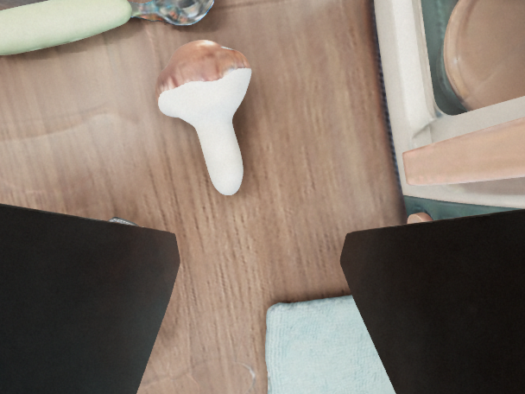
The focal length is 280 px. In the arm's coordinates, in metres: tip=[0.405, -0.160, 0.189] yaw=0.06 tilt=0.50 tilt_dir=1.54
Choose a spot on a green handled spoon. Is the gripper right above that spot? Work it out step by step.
Green handled spoon: pixel (36, 21)
Going straight down, the gripper lands at: (245, 209)
Offset right in the picture ~ -0.117 m
Offset up in the picture ~ 0.107 m
Picture right, in the arm's axes = (cos(yaw), sin(yaw)) = (cos(0.06), sin(0.06)) = (0.998, 0.060)
Picture up, in the arm's axes = (-sin(yaw), cos(yaw)) = (-0.060, 0.998)
Move = offset right * picture right + offset up * picture up = -0.117 * (0.998, 0.060) + 0.107 * (-0.060, 0.998) = (-0.123, 0.100) m
Target = tip + move = (0.405, -0.160) + (-0.123, 0.100) = (0.282, -0.060) m
Length of the move = sqrt((-0.123)**2 + 0.100**2) = 0.159 m
Lined up (within 0.02 m)? 0.159 >= 0.02, so no
